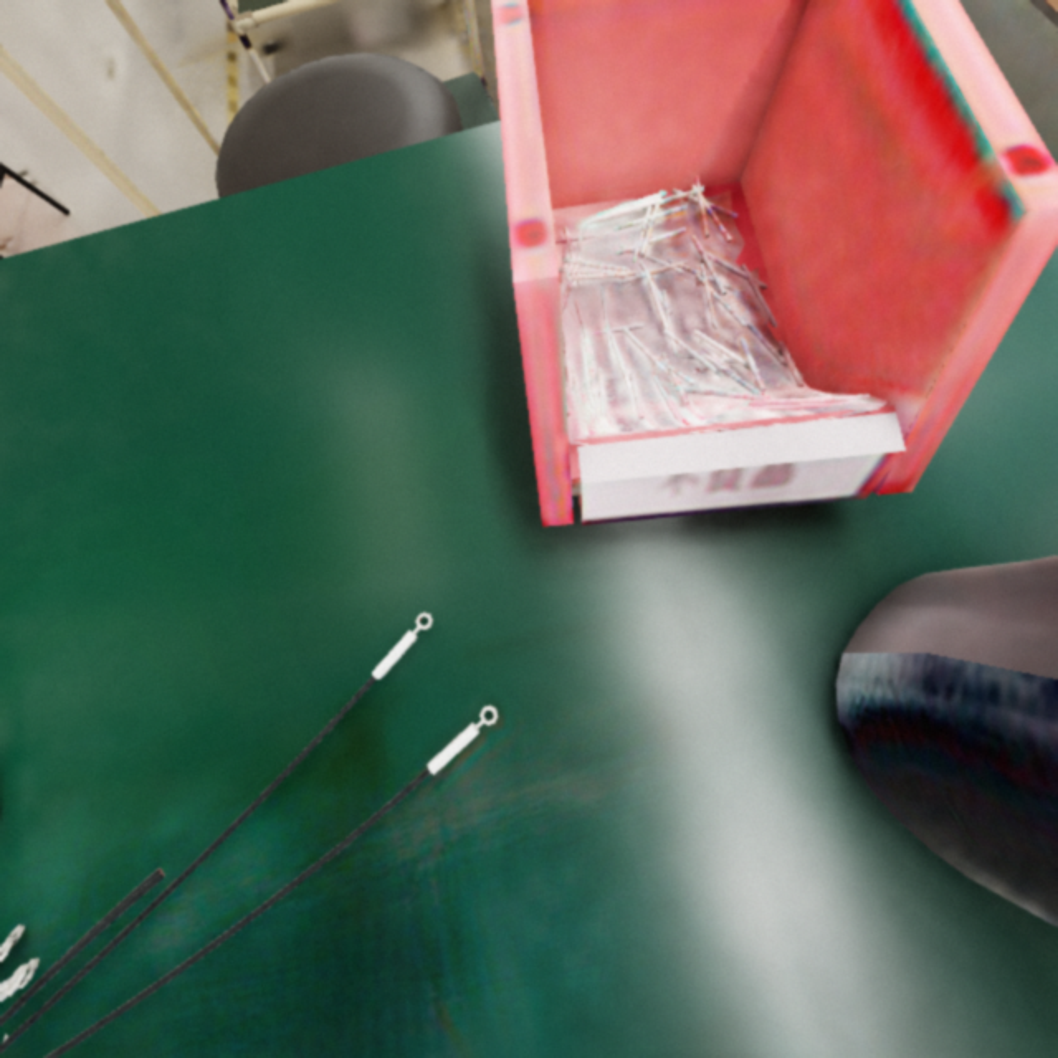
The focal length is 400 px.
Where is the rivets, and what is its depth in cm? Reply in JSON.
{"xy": [652, 296], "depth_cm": 15.6}
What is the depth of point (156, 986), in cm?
11.0
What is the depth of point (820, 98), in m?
0.120
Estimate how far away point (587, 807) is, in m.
0.117
